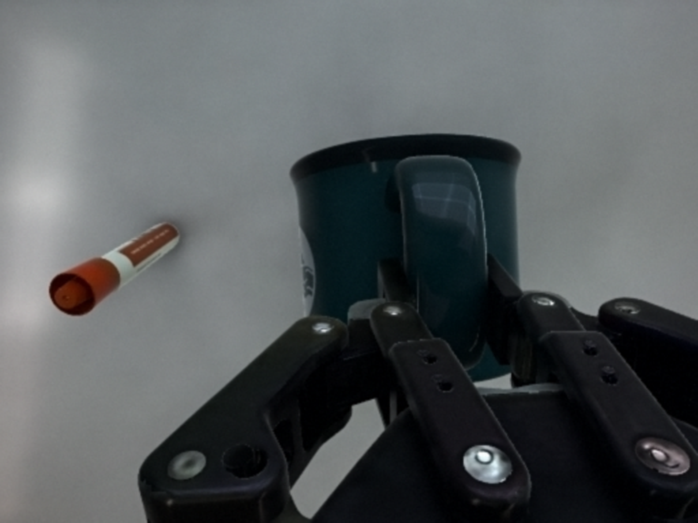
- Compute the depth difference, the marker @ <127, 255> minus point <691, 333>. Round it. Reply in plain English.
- The distance from the camera to the marker @ <127, 255> exceeds that to point <691, 333> by 14 cm.
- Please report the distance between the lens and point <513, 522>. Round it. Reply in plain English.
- Measured from the camera, point <513, 522> is 7 cm away.
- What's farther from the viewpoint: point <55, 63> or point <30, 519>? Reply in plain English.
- Of point <55, 63> and point <30, 519>, the one with the larger depth is point <30, 519>.
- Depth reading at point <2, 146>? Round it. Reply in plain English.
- Point <2, 146> is at a depth of 30 cm.
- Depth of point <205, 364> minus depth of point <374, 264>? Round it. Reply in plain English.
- The front-to-back separation from point <374, 264> back to point <205, 364> is 15 cm.
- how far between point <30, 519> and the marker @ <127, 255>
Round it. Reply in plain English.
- The distance separating point <30, 519> and the marker @ <127, 255> is roughly 27 cm.
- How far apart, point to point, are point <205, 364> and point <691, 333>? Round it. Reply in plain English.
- The straight-line distance between point <205, 364> and point <691, 333> is 30 cm.
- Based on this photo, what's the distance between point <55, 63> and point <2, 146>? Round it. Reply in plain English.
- The vector from point <55, 63> to point <2, 146> has a length of 6 cm.
